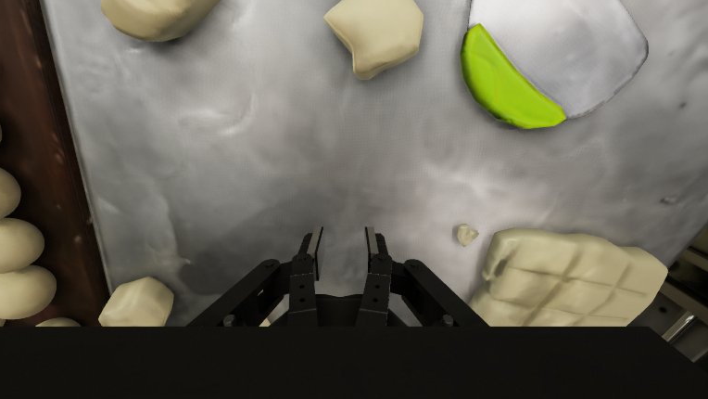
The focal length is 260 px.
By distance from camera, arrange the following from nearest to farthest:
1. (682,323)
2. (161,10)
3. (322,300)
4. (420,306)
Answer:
1. (322,300)
2. (420,306)
3. (161,10)
4. (682,323)

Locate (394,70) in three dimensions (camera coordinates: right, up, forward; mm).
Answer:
(34, 109, 220)

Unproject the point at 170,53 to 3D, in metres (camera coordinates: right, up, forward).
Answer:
(-0.152, 0.121, 0.213)

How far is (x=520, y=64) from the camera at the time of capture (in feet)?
0.700

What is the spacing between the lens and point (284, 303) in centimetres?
33.0

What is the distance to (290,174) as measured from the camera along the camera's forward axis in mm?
258

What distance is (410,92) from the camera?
227 mm

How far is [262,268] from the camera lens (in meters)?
0.147

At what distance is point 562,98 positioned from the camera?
0.225 m

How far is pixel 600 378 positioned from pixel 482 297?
0.321m

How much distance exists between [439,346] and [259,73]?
24.4 cm

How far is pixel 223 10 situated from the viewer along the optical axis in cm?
20.1

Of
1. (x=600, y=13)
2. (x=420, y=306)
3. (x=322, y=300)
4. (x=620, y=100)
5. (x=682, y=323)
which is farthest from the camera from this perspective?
(x=682, y=323)

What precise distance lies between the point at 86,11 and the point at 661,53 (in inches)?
18.35

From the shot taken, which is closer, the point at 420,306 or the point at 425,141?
the point at 420,306

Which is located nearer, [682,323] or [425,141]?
[425,141]

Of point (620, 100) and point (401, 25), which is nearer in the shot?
point (401, 25)

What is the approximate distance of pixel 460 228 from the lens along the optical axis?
276 millimetres

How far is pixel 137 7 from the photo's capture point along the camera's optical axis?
0.567 feet

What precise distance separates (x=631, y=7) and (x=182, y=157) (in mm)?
402

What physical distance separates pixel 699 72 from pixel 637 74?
0.053 metres

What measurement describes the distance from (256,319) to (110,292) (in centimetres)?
31.7

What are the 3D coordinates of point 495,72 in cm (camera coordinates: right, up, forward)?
(11.4, 10.2, 20.8)
